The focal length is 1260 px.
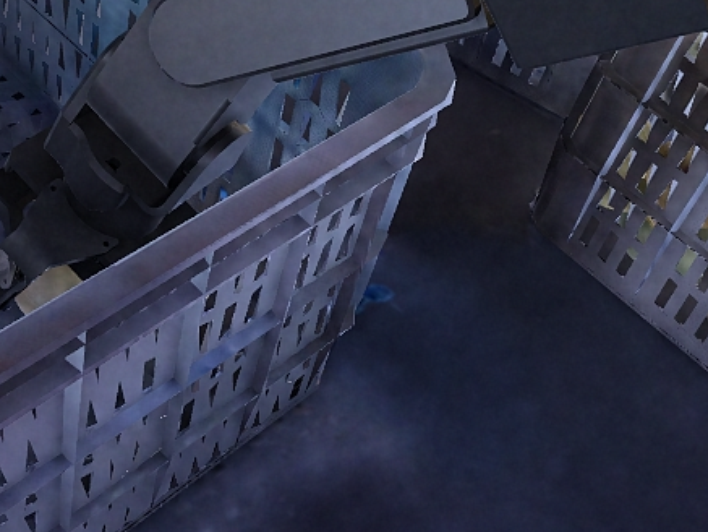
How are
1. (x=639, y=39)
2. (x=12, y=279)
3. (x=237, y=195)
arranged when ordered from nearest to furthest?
(x=639, y=39), (x=237, y=195), (x=12, y=279)

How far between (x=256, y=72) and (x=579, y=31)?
5.36 inches

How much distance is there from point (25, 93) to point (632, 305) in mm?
474

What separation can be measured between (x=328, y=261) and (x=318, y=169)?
0.124 metres

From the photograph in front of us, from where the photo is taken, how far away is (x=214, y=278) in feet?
1.888

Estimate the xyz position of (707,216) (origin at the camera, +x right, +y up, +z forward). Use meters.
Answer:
(0.232, 0.033, 0.846)

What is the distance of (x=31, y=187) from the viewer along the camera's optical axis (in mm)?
643

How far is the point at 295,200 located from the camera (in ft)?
1.923

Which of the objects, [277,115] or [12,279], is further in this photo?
[277,115]

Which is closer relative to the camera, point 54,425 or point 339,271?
point 54,425

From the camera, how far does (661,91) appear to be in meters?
0.824

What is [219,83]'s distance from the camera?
54.2 centimetres

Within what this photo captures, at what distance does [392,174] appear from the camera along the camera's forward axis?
0.642 meters

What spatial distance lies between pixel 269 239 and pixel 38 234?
12.0cm

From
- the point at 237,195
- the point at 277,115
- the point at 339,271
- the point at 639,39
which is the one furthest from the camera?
the point at 277,115

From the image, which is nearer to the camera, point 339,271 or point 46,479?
point 46,479

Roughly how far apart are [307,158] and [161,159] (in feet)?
0.226

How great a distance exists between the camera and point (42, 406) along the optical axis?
54.6 centimetres

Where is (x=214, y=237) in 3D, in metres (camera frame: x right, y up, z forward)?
(-0.059, 0.012, 0.533)

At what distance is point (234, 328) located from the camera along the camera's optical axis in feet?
2.128

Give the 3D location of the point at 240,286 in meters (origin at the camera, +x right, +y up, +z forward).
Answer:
(-0.056, -0.010, 0.619)

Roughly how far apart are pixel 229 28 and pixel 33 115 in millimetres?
428

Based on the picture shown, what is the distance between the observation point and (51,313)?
490 millimetres
